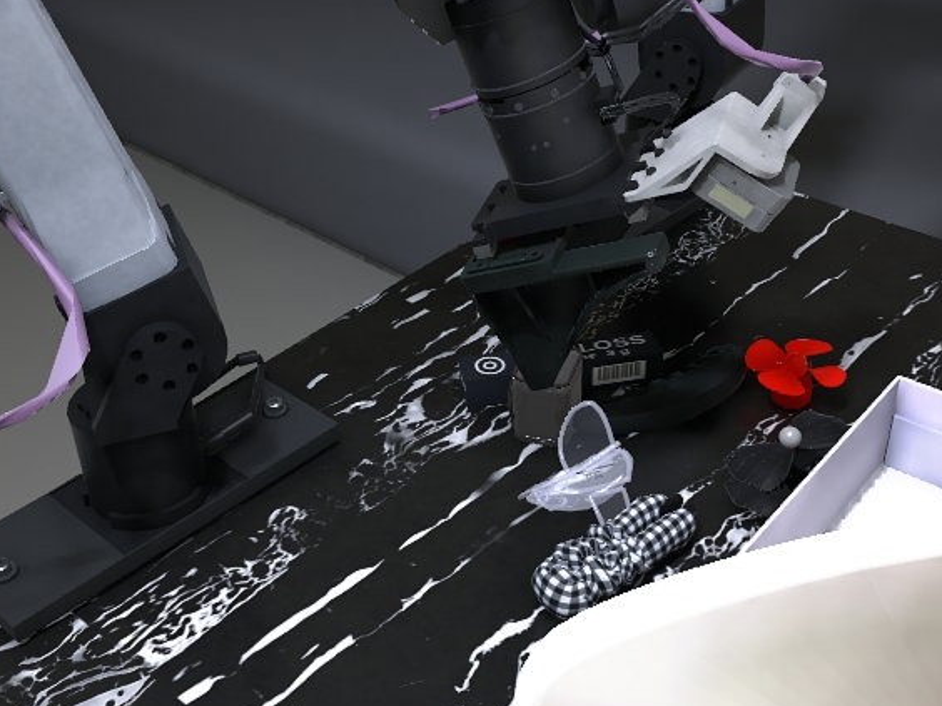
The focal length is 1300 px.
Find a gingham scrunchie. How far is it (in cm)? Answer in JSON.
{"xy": [607, 554], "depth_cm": 62.6}
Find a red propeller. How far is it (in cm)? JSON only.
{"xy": [792, 379], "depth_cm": 73.1}
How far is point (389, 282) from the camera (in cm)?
172.9
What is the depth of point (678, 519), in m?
0.642
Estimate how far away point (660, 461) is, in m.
0.712
